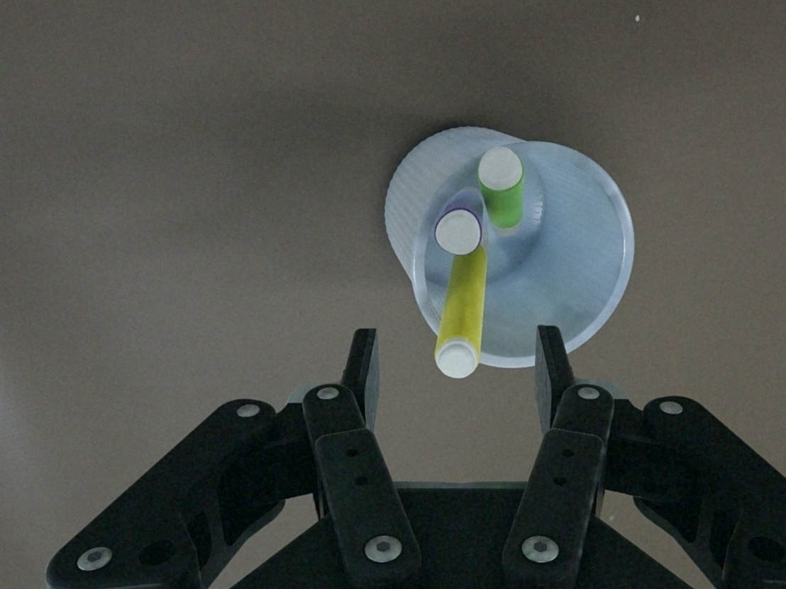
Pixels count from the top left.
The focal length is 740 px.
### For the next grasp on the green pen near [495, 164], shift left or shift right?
right

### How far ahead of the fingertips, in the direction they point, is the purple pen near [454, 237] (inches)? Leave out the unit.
1.1

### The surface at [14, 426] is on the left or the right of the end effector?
left

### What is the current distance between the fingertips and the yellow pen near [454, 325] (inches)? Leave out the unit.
1.7

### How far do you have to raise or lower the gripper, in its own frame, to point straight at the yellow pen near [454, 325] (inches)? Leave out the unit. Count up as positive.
-0.4

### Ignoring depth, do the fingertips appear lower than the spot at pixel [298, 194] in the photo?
yes

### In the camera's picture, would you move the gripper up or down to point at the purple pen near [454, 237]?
up

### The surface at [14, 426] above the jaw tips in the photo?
no

